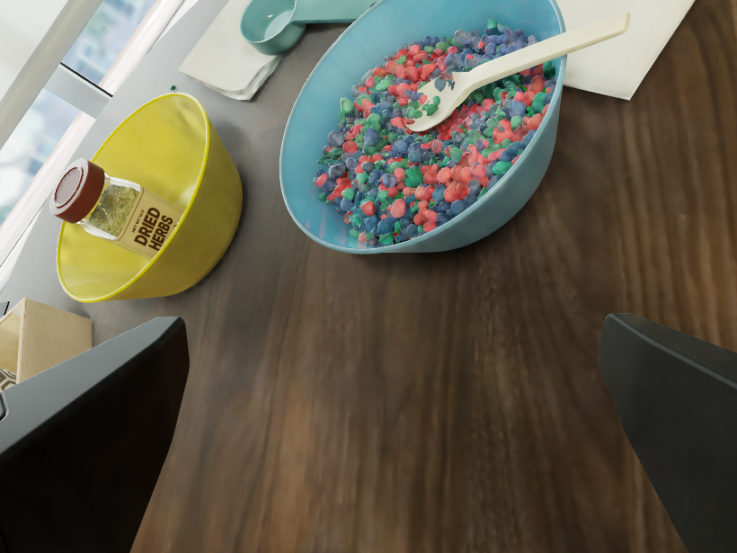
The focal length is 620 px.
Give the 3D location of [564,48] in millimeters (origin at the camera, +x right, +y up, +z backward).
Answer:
(86, 100, -269)

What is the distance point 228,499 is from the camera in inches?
15.15

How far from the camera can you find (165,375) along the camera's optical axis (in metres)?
0.095

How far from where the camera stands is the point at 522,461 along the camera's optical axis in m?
0.286

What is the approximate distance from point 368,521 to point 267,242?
217 millimetres

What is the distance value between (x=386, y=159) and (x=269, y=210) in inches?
5.72

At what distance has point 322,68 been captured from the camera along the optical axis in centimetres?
38.5

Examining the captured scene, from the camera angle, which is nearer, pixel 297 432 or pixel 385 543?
pixel 385 543

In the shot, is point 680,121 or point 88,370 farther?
point 680,121

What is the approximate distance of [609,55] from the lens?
0.337 m

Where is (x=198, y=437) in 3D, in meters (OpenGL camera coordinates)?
(-0.116, -0.109, -0.422)

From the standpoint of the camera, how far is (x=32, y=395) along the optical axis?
72 mm

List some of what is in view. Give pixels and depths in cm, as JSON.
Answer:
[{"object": "blue bowl", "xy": [424, 0], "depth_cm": 36.3}, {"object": "teal measuring scoop", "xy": [270, 27], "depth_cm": 55.2}, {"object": "spoon", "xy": [530, 58], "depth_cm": 28.4}]

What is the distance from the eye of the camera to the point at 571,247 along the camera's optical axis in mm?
312

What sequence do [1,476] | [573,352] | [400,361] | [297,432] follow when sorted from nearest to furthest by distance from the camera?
[1,476] → [573,352] → [400,361] → [297,432]

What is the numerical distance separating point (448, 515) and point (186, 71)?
1.604 ft

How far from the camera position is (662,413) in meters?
0.090

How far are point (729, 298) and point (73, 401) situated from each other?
0.266m
